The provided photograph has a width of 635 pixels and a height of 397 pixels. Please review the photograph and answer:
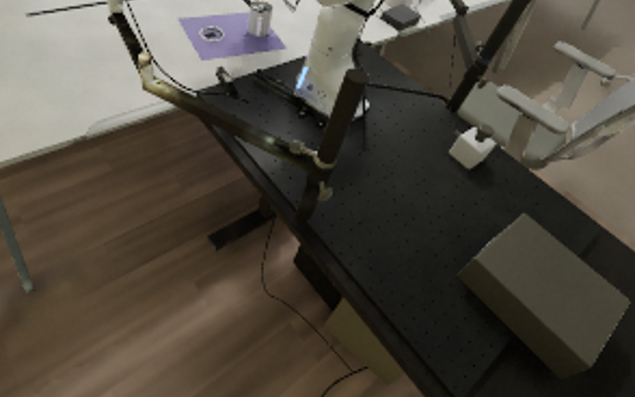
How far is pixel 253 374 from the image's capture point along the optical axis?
1487mm

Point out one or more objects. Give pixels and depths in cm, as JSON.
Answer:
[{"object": "purple sheet", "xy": [240, 42], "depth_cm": 137.4}]

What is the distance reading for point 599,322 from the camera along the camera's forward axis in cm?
85.2

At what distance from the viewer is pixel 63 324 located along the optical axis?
1.40 m

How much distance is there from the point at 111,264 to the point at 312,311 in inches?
31.34

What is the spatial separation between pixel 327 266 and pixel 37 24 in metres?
1.21

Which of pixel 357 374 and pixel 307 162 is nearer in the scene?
pixel 307 162

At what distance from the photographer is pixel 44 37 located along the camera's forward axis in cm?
114.9

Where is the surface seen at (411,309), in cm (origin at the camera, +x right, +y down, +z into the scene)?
(16.8, 19.9, 85.1)

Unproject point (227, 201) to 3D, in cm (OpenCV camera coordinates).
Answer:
(-43.3, -1.2, 184.2)

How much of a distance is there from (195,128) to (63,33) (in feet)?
2.91

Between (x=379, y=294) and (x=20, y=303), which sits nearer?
(x=379, y=294)

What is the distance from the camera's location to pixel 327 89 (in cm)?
103.6

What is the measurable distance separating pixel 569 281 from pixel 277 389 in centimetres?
99.3

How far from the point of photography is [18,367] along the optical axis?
1.30 meters

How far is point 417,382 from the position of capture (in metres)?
0.80

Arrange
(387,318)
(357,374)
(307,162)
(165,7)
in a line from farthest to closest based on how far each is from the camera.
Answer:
1. (357,374)
2. (165,7)
3. (387,318)
4. (307,162)

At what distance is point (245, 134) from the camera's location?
0.77m
